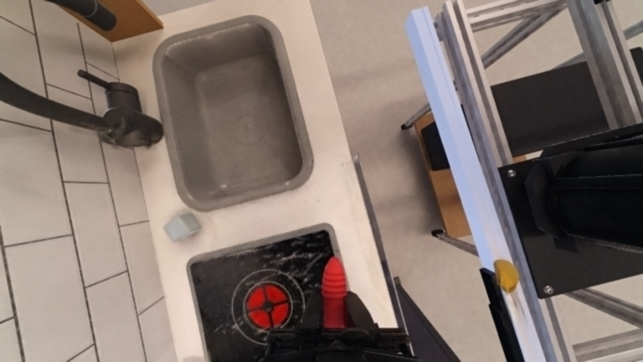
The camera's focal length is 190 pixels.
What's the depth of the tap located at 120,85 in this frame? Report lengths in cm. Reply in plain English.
Roughly 21.7 centimeters.
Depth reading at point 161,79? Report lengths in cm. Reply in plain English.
Somewhere near 25.0 centimeters.
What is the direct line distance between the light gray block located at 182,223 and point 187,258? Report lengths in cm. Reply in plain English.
Just about 5.7 centimeters.
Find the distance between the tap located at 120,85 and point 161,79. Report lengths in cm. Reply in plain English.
That's roughly 4.6 centimeters.
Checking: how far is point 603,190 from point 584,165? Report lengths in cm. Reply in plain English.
Just about 2.7 centimeters.
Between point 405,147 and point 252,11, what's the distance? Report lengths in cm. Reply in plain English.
68.6 centimeters
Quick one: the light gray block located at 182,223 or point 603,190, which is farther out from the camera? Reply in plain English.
It's the light gray block located at 182,223.
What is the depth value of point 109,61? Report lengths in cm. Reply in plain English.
Roughly 24.9 centimeters.
